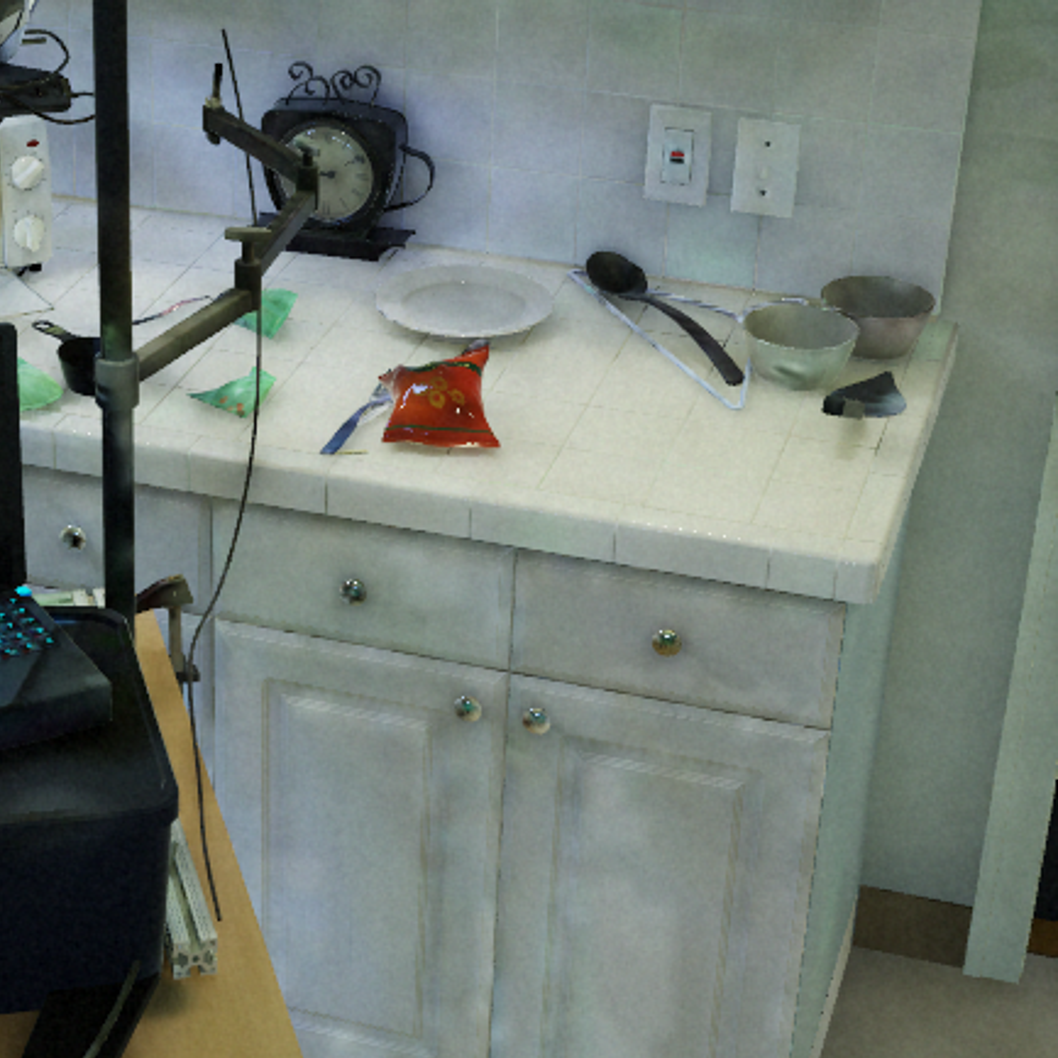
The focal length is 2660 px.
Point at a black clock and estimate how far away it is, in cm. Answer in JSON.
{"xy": [370, 142], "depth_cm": 323.2}
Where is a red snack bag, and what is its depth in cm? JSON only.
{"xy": [443, 421], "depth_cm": 281.9}
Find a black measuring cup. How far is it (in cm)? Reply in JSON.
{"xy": [81, 370], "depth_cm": 292.7}
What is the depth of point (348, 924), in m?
3.077
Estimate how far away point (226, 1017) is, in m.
2.191
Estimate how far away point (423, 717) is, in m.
2.911
